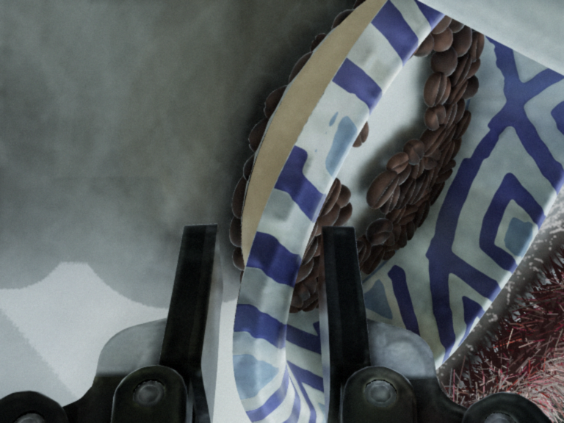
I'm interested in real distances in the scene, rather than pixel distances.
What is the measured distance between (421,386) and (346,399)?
1.6 cm

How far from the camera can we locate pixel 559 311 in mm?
392

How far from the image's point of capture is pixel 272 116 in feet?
0.476

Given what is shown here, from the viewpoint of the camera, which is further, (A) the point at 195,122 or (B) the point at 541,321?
(B) the point at 541,321

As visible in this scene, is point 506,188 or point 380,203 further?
point 506,188

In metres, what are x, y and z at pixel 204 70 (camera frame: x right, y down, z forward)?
(-0.016, -0.028, 0.132)

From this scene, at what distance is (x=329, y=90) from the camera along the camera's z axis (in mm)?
108

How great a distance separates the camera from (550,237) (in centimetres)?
39.6

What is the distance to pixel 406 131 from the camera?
20.2cm

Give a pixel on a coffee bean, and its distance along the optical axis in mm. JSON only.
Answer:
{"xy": [414, 212], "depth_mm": 223}

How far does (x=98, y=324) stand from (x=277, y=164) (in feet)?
0.177

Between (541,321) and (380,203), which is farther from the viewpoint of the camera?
(541,321)

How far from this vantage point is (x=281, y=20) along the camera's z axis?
14.1cm

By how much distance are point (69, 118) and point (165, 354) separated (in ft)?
0.146

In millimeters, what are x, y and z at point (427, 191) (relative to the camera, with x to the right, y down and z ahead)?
(49, -7, 221)

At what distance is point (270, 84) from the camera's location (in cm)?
14.9

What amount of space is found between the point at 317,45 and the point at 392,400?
0.259 feet

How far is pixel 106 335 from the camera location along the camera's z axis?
0.491ft
